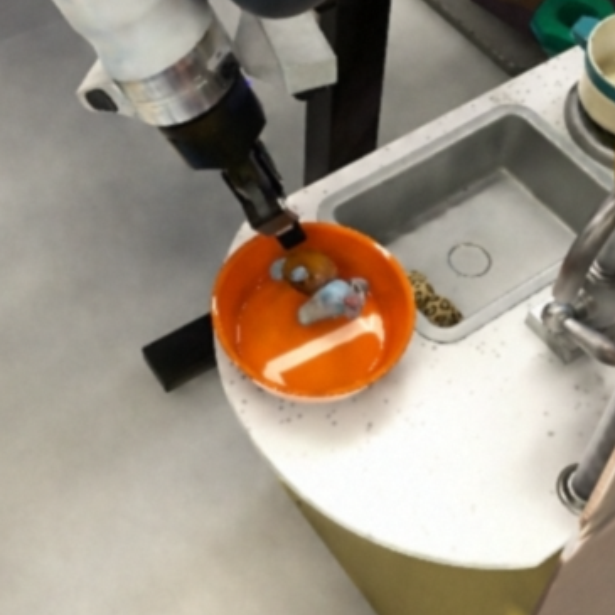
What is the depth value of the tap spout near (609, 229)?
770 mm.
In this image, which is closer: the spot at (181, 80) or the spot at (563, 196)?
The spot at (181, 80).
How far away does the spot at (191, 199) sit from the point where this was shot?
1753 mm.
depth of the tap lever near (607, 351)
865 mm.
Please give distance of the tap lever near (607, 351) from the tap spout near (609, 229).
129 mm.
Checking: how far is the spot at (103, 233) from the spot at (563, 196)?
836 mm.
